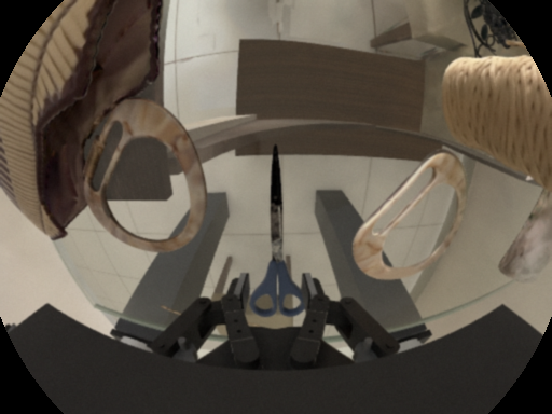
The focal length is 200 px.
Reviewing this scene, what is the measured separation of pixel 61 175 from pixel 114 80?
0.137 m

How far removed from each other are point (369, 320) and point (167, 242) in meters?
0.191

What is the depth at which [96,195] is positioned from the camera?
0.160 meters

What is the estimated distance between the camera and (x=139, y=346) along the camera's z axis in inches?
12.15

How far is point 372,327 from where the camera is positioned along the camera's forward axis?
97 mm

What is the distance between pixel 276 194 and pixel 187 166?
7.6 centimetres

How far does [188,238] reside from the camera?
0.185 meters

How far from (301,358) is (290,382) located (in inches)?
2.96

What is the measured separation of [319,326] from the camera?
9.8 centimetres

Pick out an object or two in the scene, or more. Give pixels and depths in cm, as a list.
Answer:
- scissors (271,278): 20.5 cm
- marbled ring handle (368,257): 19.6 cm

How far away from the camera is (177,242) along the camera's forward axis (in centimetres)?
18.7

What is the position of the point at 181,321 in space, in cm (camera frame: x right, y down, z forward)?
(-5.7, 7.0, 10.2)

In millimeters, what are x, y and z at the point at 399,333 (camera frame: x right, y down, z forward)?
(273, 280, 334)

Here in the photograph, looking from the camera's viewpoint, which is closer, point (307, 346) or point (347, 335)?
point (307, 346)

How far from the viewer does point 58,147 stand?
4.92 inches

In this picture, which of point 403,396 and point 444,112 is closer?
point 403,396

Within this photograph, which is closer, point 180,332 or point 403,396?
point 403,396

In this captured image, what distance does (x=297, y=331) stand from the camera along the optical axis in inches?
4.00
